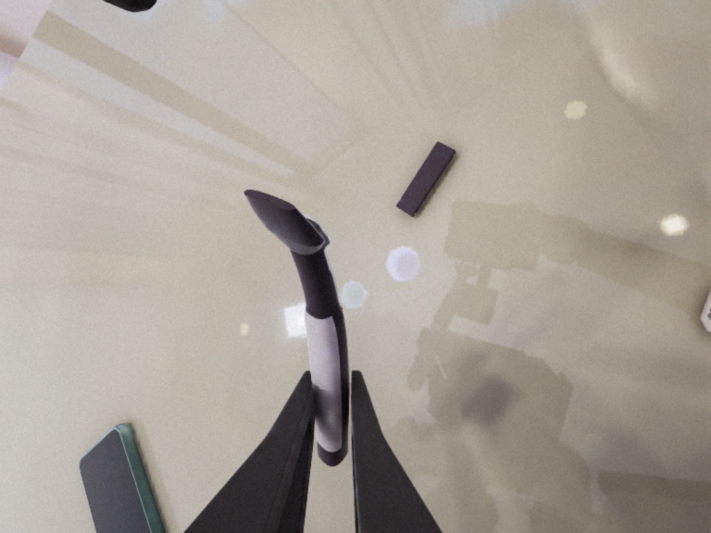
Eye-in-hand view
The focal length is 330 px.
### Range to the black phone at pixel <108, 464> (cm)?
28.3

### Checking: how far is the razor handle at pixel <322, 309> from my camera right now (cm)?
9.0

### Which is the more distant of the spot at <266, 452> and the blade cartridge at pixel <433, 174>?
blade cartridge at pixel <433, 174>

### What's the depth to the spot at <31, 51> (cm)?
43.2

